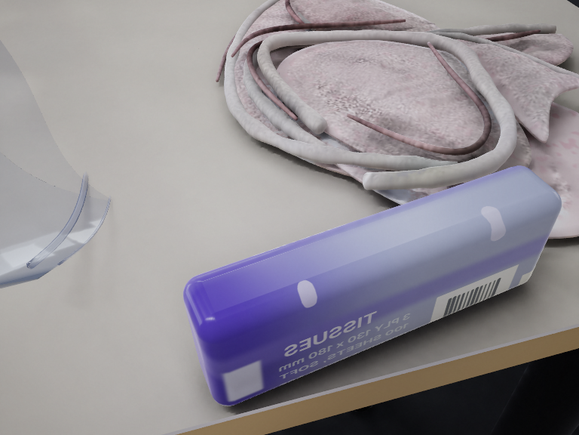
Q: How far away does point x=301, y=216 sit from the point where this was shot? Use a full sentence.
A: The camera is separated from point x=301, y=216 by 24.2 centimetres.
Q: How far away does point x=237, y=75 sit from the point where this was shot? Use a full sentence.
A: The camera is separated from point x=237, y=75 by 31.2 centimetres.
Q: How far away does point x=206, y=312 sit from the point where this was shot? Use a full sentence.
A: The camera is separated from point x=206, y=312 by 15.0 centimetres.
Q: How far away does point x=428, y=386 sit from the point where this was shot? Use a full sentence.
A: The camera is separated from point x=428, y=386 by 20.2 centimetres.
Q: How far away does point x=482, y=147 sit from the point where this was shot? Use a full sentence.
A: The camera is separated from point x=482, y=147 by 24.8 centimetres.
